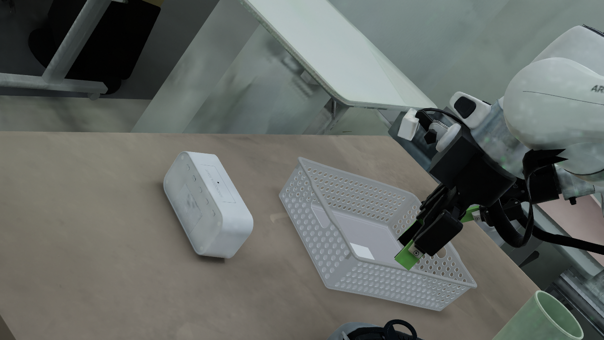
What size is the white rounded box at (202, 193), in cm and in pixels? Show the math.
True span ≈ 14.8 cm
Edge pixels: (181, 152), (234, 254)
Span in pixels = √((234 − 181)² + (254 − 152)²) = 115 px
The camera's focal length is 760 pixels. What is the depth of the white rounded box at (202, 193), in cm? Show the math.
Distance = focal length × true span ÷ span in pixels = 760 × 14.8 ÷ 115 = 97.8 cm
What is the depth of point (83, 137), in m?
0.97
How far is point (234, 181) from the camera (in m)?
1.14
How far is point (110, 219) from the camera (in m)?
0.88
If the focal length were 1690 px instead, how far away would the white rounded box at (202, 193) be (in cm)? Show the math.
Distance = focal length × true span ÷ span in pixels = 1690 × 14.8 ÷ 115 = 217.5 cm
